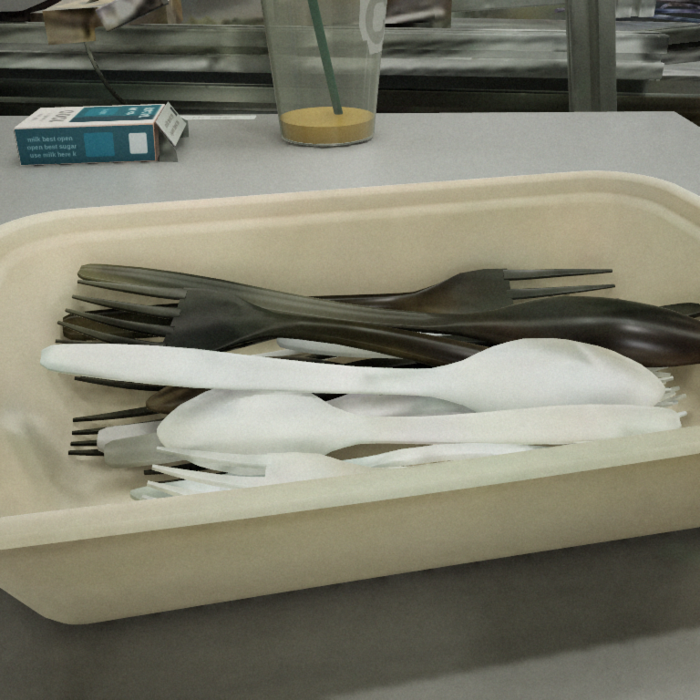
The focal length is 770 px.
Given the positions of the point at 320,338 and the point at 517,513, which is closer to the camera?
the point at 517,513

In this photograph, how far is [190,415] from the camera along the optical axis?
19.1 cm

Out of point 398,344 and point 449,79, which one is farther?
point 449,79

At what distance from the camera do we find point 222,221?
0.245 m

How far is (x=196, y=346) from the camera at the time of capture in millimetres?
213

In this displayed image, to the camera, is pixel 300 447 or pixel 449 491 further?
pixel 300 447

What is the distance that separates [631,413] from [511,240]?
9.3 cm

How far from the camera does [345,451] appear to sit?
207 mm

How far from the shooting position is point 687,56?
2.356 feet

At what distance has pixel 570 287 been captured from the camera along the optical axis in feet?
0.859

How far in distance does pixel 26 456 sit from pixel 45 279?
0.229 feet

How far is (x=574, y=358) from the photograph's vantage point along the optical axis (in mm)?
196

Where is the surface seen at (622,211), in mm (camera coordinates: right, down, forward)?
(93, -47, 263)

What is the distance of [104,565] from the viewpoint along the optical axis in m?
0.135

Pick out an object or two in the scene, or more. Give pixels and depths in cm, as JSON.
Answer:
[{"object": "small teal box", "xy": [65, 126], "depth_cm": 47.5}, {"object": "black plastic fork", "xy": [212, 327], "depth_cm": 21.7}, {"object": "white plastic spoon", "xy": [557, 375], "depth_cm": 19.4}]

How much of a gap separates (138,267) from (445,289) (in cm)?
9.7

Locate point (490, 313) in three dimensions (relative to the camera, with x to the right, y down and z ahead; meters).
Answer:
(0.040, -0.010, 0.220)

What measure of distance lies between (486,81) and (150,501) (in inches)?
27.46
